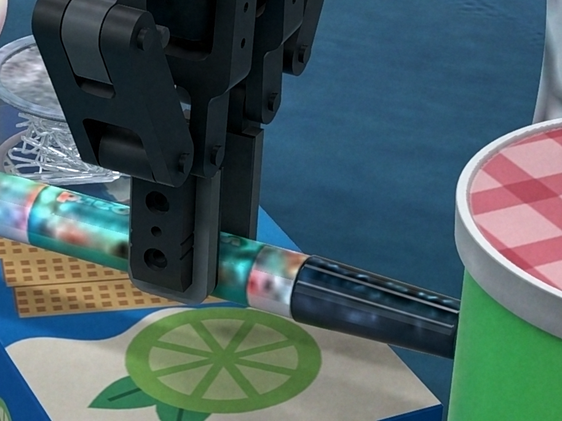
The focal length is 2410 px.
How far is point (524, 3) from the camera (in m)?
0.95
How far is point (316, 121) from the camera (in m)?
0.85
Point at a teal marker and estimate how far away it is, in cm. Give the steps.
Location: (91, 222)
Endpoints: (32, 245), (49, 185)
Span in pixels = √((49 − 32)² + (245 − 185)²) = 62 px
True span ≈ 1.6 cm
Distance = focal length × true span ÷ span in pixels = 2410 × 1.6 ÷ 62 = 62.2 cm
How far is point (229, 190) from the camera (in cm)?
61.2
